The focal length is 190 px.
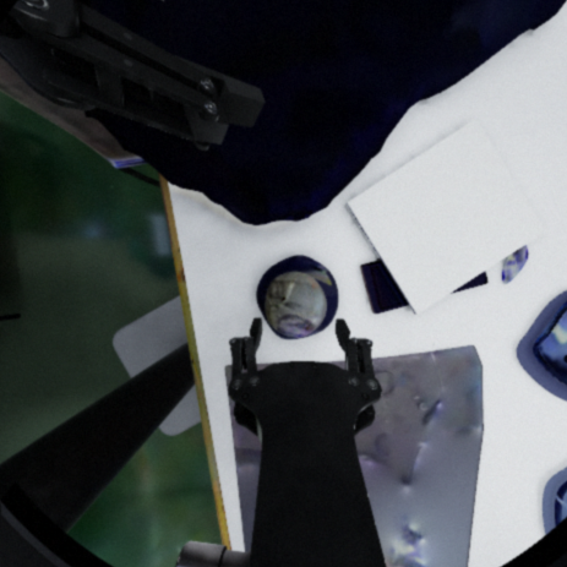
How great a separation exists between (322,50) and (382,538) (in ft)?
2.02

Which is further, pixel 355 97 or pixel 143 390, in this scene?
pixel 143 390

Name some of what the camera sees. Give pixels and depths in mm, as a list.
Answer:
- dark blue tray (560,334): 257 mm
- dark flat block (379,288): 254 mm
- white square slab (463,199): 240 mm

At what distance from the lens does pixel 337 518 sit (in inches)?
2.70

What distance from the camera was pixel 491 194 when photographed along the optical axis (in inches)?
9.38

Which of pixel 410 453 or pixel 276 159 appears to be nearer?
pixel 276 159

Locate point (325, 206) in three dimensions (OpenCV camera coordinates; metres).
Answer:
(0.051, -0.095, 0.219)

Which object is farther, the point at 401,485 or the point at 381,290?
the point at 401,485

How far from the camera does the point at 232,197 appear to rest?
0.21m

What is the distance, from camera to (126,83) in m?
0.07

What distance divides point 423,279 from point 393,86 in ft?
0.76

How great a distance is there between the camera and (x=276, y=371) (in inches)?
4.82

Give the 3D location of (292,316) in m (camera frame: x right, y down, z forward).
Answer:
(0.010, 0.032, 0.194)

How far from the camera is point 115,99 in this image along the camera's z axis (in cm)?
6.4

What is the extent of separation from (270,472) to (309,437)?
2.1 cm

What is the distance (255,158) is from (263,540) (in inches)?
10.49

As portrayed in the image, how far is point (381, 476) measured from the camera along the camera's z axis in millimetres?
275

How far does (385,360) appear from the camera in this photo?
0.875 ft
